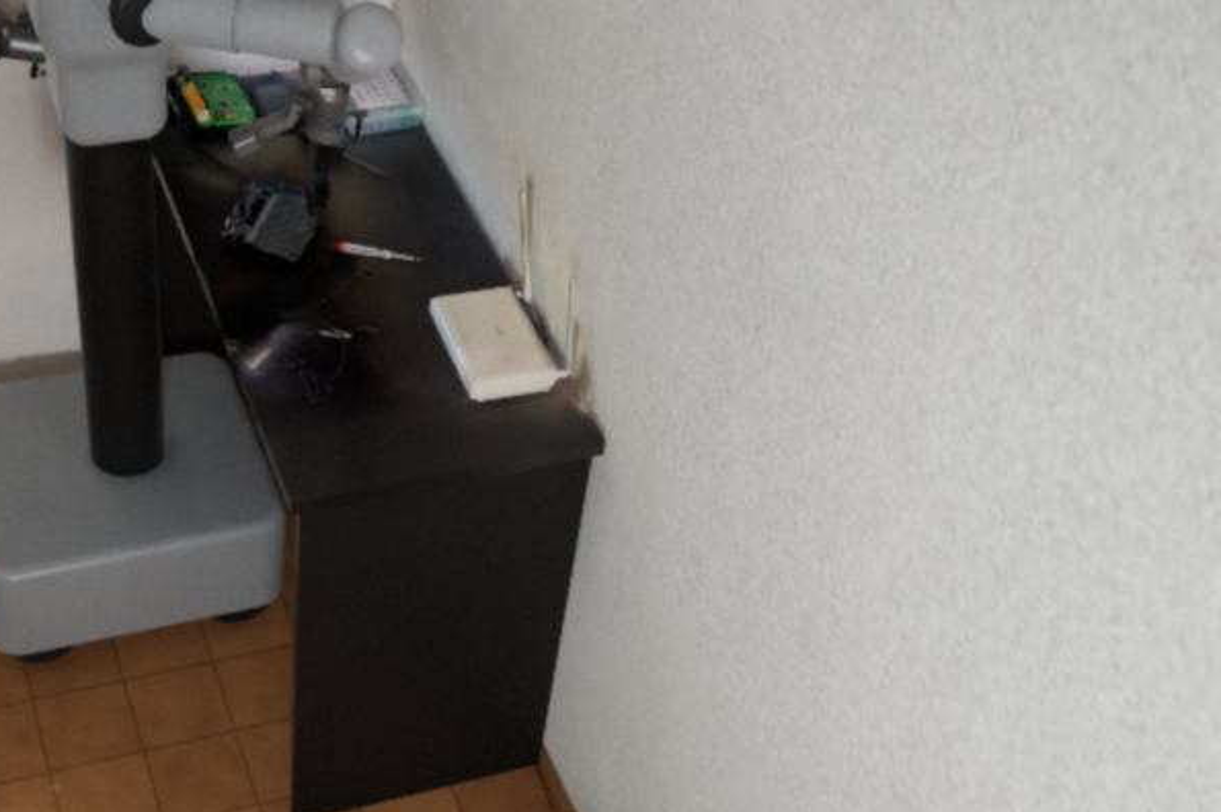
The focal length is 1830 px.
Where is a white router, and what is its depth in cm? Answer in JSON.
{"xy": [495, 363], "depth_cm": 259.2}
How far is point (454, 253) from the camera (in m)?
2.832
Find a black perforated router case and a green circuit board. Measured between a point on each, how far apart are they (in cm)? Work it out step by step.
Black perforated router case: at (282, 240), depth ≈ 281.8 cm
Green circuit board: at (214, 99), depth ≈ 306.3 cm
Gap across the image ≈ 29.5 cm
Depth gap = 306.3 - 281.8 = 24.5 cm
Distance = √(gap across the image² + depth gap²) = √(29.5² + 24.5²) = 38.3 cm
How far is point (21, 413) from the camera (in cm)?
322.0
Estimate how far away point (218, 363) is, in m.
3.350
